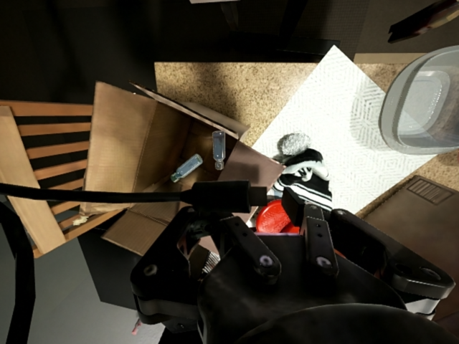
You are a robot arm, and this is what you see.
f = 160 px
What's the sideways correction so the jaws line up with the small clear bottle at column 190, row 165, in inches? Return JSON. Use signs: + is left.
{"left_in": 5.1}

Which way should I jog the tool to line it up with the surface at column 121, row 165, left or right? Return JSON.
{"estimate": "left"}

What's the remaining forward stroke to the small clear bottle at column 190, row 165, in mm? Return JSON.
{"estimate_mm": 301}

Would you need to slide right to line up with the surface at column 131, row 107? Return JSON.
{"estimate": false}

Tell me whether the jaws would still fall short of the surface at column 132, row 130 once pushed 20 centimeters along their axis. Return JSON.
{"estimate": false}

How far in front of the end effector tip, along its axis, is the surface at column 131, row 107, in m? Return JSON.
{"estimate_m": 0.124}

